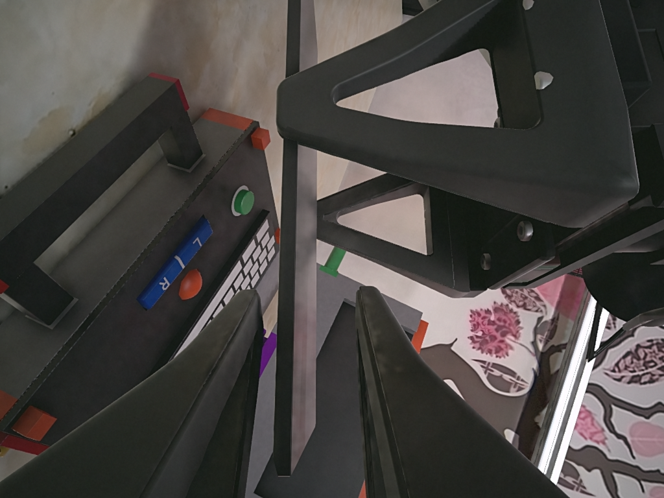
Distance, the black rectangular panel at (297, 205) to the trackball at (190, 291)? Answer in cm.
17.4

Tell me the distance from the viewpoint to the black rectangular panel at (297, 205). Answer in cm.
10.3

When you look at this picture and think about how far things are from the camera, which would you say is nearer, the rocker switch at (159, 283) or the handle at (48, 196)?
handle

